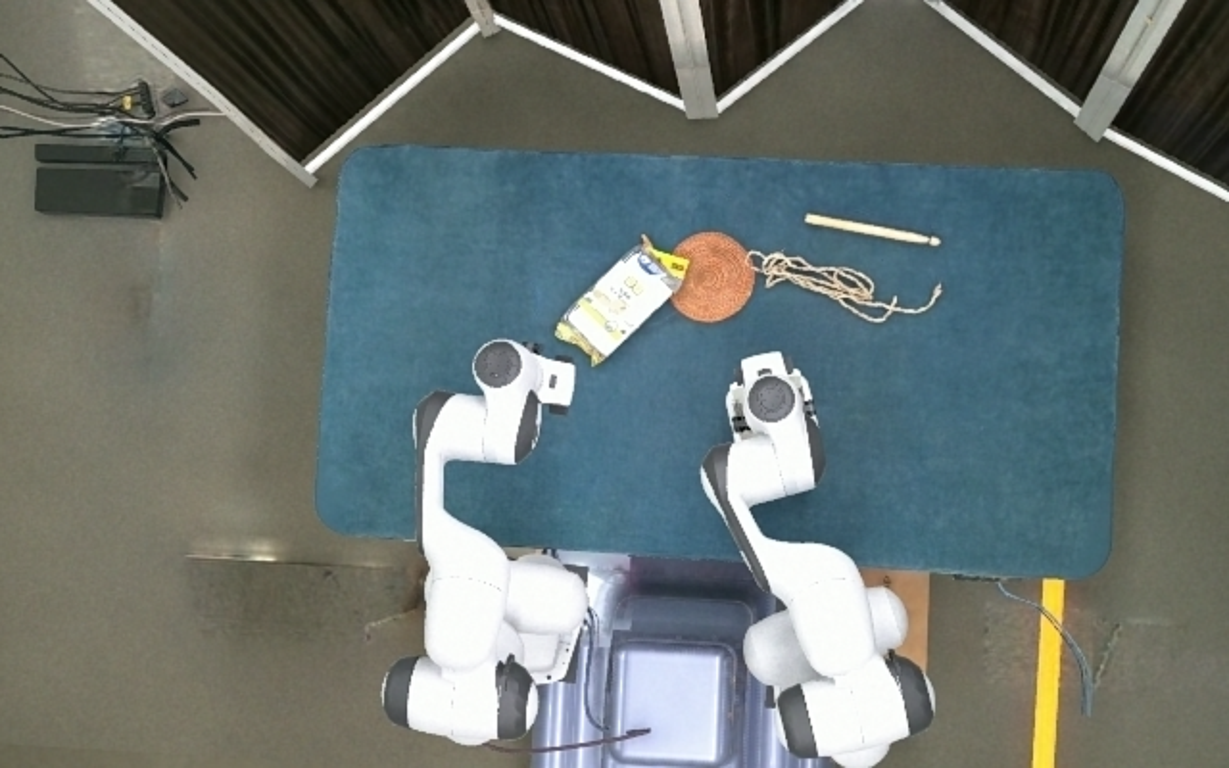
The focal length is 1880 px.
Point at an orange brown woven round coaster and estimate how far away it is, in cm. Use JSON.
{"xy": [711, 298], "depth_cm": 330.7}
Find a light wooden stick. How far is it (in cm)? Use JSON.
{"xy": [840, 225], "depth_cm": 328.7}
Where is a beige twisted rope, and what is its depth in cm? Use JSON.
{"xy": [855, 296], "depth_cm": 328.2}
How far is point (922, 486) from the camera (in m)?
3.24
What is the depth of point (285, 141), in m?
3.87
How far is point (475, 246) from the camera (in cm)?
336.5
